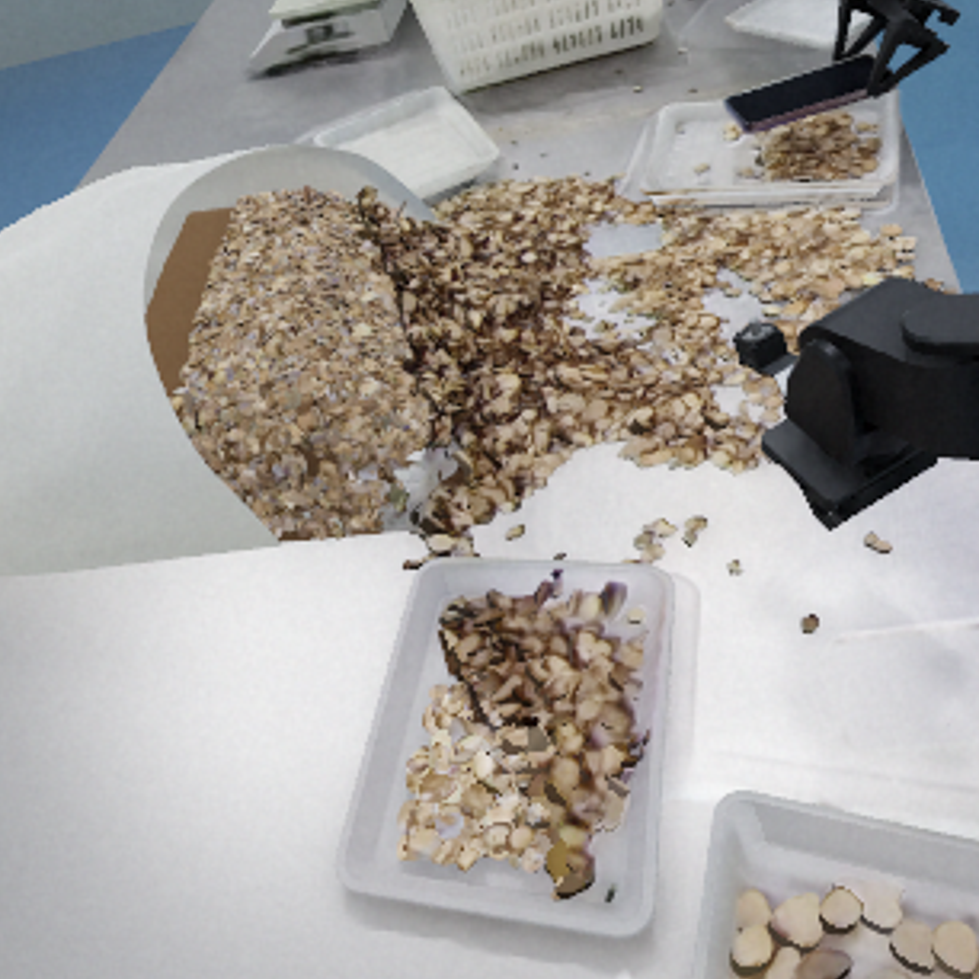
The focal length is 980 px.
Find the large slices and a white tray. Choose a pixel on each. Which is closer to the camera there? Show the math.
Large slices: at (881, 903), depth ≈ 56.4 cm
White tray: at (487, 894), depth ≈ 62.4 cm
Compare the depths: 56.4 < 62.4
Answer: large slices
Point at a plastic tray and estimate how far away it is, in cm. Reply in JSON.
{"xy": [679, 180], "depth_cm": 114.5}
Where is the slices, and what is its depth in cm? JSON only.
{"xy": [497, 779], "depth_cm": 67.4}
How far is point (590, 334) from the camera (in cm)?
99.9
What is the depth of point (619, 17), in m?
1.37
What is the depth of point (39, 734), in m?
0.83
